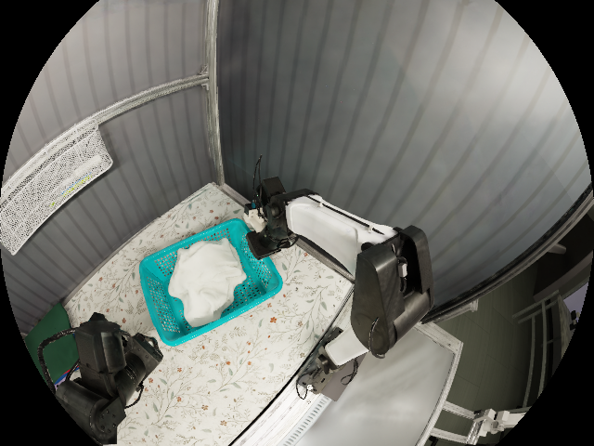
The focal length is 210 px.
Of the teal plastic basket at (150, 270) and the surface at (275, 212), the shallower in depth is the surface at (275, 212).
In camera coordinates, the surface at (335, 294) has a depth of sixty-two centimetres.
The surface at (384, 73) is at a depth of twenty-eight centimetres.
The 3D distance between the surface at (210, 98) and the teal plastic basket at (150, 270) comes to fifty-eight centimetres.
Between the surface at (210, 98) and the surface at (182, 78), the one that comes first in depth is the surface at (182, 78).
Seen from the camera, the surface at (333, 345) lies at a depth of thirty-four centimetres.
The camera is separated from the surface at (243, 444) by twenty-nine centimetres.
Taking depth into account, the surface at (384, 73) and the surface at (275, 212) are thirty-two centimetres apart.
